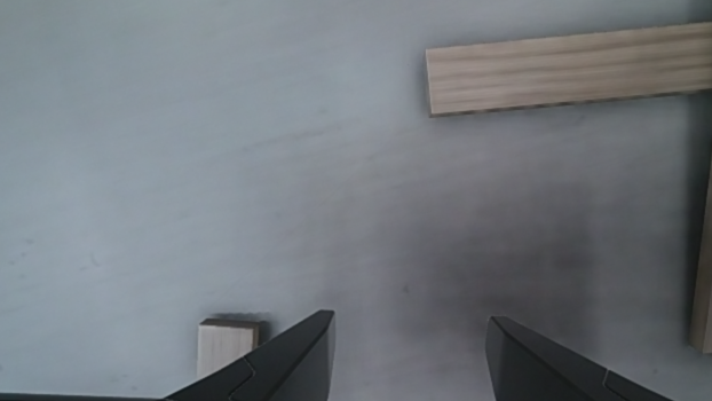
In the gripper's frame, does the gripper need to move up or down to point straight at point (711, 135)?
up
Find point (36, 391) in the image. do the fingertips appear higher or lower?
higher
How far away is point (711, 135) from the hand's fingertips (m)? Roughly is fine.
0.11 meters
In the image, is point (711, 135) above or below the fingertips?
above
